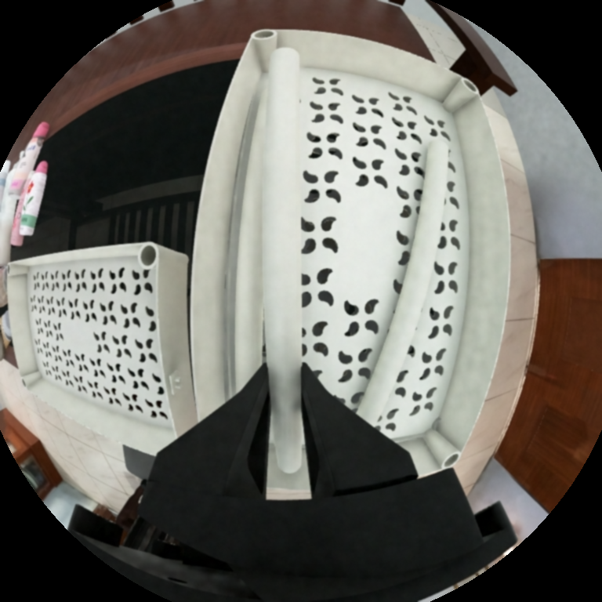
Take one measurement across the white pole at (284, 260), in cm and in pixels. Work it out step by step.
Actual size ≈ 1.6 cm
Endpoints: (262, 260), (300, 260)
Size in pixels = 300 − 262 = 38 px
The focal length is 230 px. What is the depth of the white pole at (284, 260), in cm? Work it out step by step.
Depth = focal length × actual size / size in pixels = 230 × 1.6 / 38 = 9.7 cm
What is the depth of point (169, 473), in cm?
3.2
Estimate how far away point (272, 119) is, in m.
0.077
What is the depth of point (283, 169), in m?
0.081
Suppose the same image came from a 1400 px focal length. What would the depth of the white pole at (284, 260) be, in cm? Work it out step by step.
Depth = focal length × actual size / size in pixels = 1400 × 1.6 / 38 = 58.9 cm
